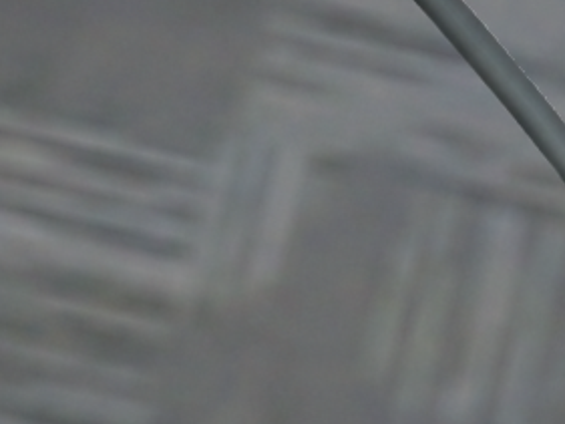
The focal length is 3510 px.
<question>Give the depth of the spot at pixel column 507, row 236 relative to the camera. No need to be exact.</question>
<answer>107 cm</answer>
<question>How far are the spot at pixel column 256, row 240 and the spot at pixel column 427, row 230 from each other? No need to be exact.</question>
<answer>5 cm</answer>
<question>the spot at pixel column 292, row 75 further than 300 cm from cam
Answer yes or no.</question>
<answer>no</answer>
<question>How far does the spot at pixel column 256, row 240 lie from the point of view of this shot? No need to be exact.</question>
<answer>107 cm</answer>
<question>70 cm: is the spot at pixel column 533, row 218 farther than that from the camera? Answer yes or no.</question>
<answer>yes</answer>
